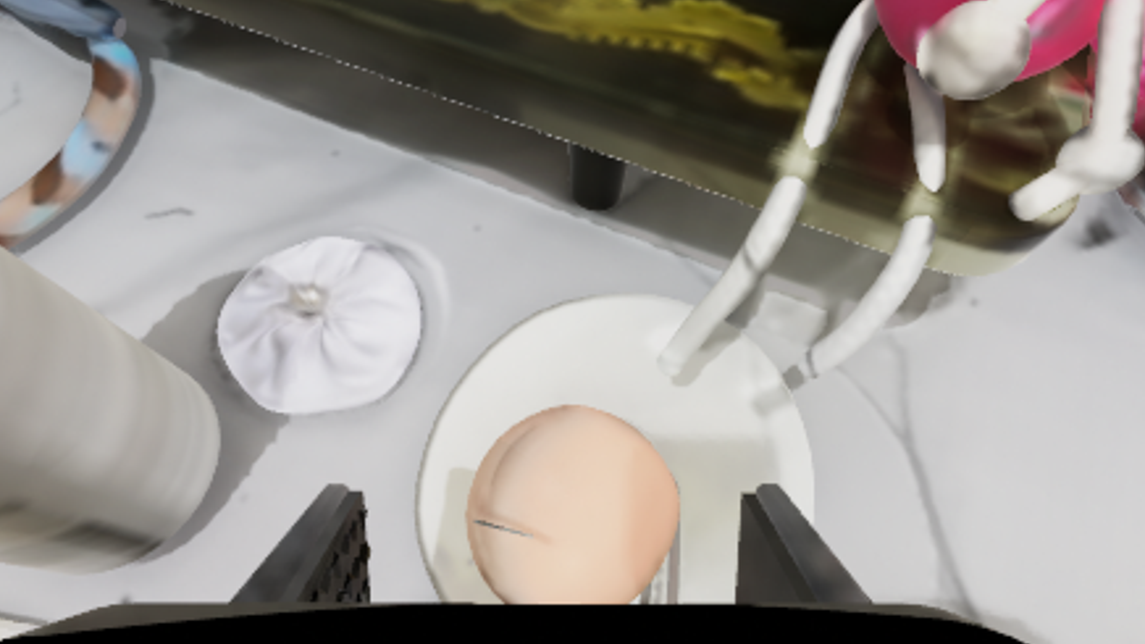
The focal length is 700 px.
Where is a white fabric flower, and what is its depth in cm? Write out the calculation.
Position in the image: (326, 314)
Endpoints: (217, 325), (420, 325)
Size in pixels = 420 − 217 = 203 px
True size ≈ 5.0 cm
Distance from the camera = focal length × true size / size in pixels = 700 × 5.0 / 203 = 17.2 cm
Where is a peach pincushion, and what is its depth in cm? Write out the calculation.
Position in the image: (597, 542)
Endpoints: (468, 504), (680, 504)
Size in pixels = 680 − 468 = 212 px
True size ≈ 4.4 cm
Distance from the camera = focal length × true size / size in pixels = 700 × 4.4 / 212 = 14.5 cm
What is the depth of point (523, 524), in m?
0.14
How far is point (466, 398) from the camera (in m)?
0.17
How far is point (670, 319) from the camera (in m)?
0.18
